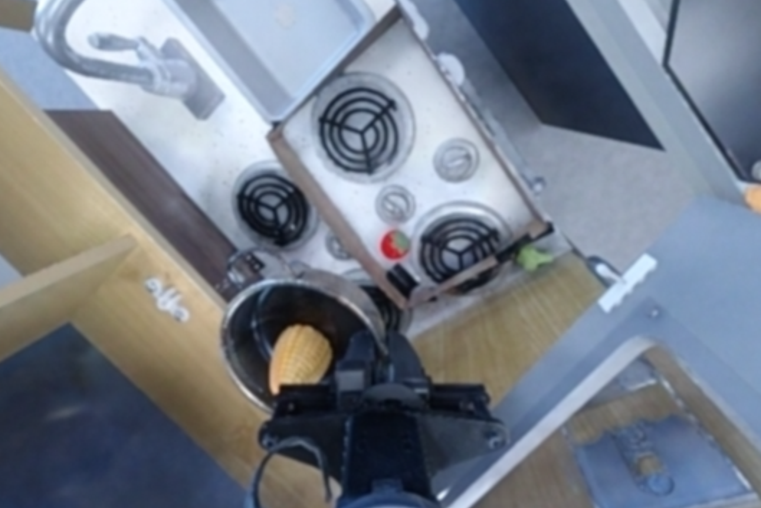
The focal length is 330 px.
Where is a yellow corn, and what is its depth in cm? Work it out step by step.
Location: (299, 344)
Opposite edges: (271, 363), (330, 347)
Size in pixels = √((330 − 271)² + (363 − 347)²) = 61 px
Real size ≈ 3.6 cm
Depth = focal length × real size / size in pixels = 330 × 3.6 / 61 = 19.5 cm
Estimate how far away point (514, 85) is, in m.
0.897
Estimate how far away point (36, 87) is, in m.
1.174
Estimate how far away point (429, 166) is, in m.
0.415
